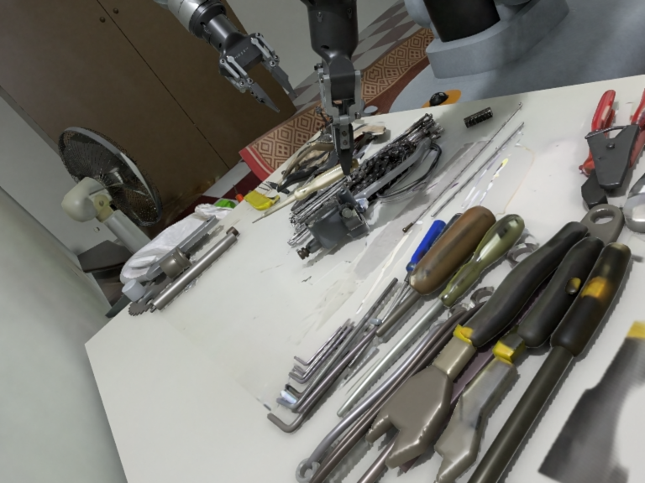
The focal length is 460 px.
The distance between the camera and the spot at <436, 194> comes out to 592 mm.
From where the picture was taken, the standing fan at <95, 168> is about 1572 mm away.
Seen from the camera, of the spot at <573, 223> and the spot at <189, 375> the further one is the spot at <189, 375>.
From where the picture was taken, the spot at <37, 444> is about 447 mm away.
